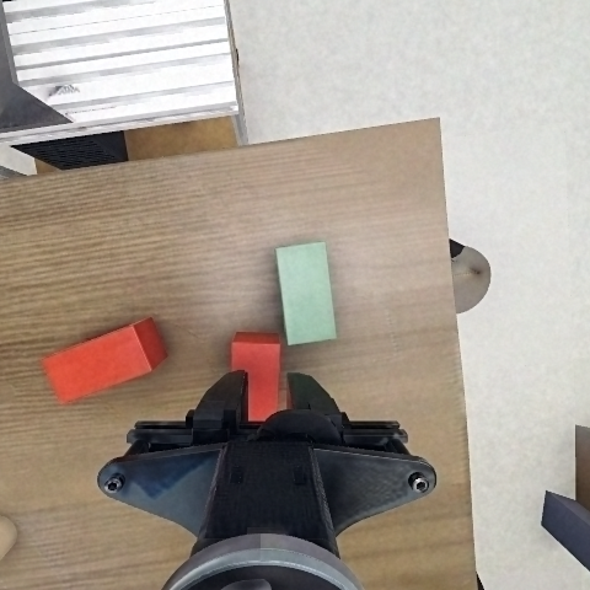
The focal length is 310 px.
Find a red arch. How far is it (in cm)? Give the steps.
Pixel: (73, 376)
Endpoints: (97, 338), (114, 384)
Apparent size = √((114 − 97)² + (384 − 338)²) = 49 px
Physical size ≈ 3.0 cm
Depth = focal length × physical size / apparent size = 310 × 3.0 / 49 = 19.0 cm
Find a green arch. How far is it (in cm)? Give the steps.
Pixel: (312, 306)
Endpoints: (299, 244), (312, 341)
Apparent size = √((312 − 299)² + (341 − 244)²) = 98 px
Physical size ≈ 5.8 cm
Depth = focal length × physical size / apparent size = 310 × 5.8 / 98 = 18.3 cm
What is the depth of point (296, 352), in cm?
22.1
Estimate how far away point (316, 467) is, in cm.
8.5
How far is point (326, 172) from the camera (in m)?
0.209
